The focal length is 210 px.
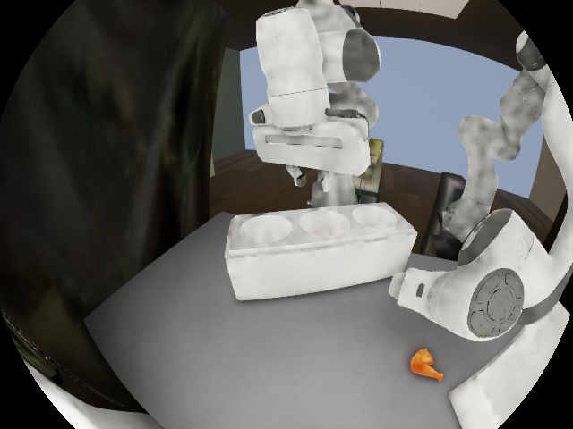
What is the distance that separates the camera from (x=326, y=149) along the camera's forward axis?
11.00 inches

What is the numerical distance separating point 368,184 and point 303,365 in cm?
84.5

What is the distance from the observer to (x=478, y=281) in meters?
0.126

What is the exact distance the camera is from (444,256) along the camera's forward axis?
0.545m

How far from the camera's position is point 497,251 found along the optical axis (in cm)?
13.6

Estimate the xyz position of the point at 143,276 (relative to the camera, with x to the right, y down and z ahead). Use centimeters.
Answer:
(-37.9, 16.5, 44.4)

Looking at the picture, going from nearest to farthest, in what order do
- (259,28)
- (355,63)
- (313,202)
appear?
(259,28)
(355,63)
(313,202)

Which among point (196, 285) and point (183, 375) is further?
point (196, 285)

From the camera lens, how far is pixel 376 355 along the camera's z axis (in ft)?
0.899

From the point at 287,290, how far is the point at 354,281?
144mm

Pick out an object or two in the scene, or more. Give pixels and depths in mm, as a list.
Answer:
- white box [282, 271]: 370 mm
- orange brown chicken leg [422, 367]: 216 mm

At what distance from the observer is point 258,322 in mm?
354

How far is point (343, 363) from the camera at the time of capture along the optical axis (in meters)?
0.271

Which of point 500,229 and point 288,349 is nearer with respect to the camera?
point 500,229

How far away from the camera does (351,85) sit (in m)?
0.499

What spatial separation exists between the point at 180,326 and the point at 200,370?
107 mm

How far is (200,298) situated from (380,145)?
0.887 m

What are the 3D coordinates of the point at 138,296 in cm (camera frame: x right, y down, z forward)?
(-35.7, 19.7, 38.4)
